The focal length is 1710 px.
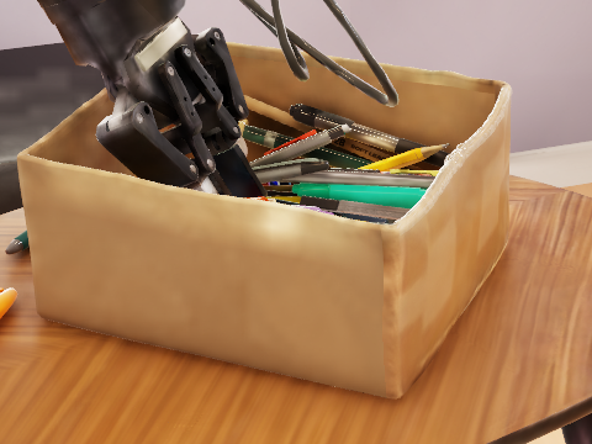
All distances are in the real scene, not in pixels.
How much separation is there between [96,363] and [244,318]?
9.1 centimetres

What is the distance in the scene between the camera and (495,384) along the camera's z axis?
931 millimetres

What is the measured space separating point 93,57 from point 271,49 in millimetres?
170

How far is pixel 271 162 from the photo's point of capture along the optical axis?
1.068m

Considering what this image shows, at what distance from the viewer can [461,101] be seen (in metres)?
1.046

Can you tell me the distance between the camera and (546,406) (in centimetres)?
91.0

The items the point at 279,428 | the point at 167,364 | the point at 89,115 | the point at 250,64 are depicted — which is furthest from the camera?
the point at 250,64

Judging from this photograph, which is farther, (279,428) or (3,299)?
(3,299)

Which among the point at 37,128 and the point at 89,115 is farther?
the point at 37,128

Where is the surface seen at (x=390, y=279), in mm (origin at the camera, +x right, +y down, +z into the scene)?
(49, 30, 883)

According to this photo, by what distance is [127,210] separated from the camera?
935mm

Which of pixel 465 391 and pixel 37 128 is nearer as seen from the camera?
pixel 465 391

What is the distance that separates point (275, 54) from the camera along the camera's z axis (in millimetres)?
1089

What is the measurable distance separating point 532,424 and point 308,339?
0.418 ft

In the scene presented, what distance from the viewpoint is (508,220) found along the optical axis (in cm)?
106.4

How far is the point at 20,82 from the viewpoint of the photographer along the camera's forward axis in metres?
2.603

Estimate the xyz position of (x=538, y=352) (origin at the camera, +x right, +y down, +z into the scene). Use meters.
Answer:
(0.136, 0.073, 0.959)

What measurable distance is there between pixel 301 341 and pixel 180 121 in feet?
0.549

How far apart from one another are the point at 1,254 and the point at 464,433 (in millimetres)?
342

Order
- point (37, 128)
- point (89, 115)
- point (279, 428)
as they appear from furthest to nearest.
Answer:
1. point (37, 128)
2. point (89, 115)
3. point (279, 428)

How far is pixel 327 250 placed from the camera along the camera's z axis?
0.894 metres

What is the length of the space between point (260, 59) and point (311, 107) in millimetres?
47

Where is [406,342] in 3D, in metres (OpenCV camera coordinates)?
(0.059, 0.064, 0.912)
